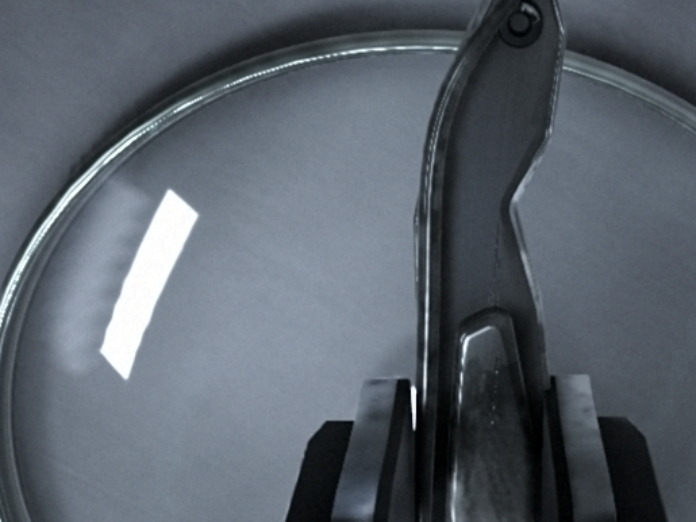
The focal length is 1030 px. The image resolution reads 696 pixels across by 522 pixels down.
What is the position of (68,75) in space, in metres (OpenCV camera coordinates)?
(-0.066, -0.044, 0.262)

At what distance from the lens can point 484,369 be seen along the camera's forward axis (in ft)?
0.44

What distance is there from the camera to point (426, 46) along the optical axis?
0.23 metres

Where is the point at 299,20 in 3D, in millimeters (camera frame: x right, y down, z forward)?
(-11, -56, 250)

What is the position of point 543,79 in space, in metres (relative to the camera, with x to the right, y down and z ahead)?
(0.023, -0.022, 0.123)

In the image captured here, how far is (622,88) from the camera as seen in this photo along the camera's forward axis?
23.2cm

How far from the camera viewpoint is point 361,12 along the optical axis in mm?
247

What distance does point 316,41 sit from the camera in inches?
9.49

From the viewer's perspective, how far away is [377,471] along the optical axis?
0.12 meters

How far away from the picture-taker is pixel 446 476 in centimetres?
14.4

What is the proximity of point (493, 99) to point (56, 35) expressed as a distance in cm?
16.3

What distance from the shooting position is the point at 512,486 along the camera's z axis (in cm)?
14.0

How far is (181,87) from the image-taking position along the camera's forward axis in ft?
0.85
